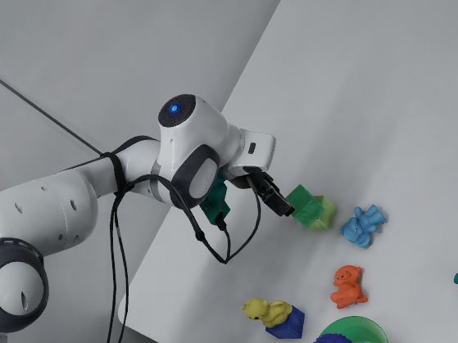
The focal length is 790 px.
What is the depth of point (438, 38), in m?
1.673
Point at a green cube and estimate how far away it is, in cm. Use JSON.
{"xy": [305, 214], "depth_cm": 157.5}
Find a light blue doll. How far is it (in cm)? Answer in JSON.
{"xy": [360, 235], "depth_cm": 156.8}
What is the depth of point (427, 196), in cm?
153.7
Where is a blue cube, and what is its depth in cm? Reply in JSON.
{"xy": [297, 319], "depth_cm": 156.8}
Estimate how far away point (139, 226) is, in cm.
189.1
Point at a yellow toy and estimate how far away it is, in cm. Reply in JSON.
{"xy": [267, 313], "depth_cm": 152.6}
